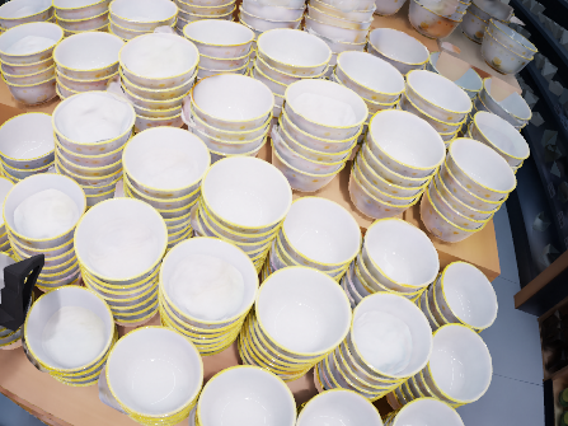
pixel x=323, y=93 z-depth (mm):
603
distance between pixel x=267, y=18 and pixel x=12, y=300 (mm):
580
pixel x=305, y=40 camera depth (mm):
648
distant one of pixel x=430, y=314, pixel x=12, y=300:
pixel x=430, y=314
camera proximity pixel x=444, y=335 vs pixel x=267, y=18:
pixel x=444, y=335
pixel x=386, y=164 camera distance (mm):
540
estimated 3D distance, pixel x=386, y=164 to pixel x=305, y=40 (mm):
269
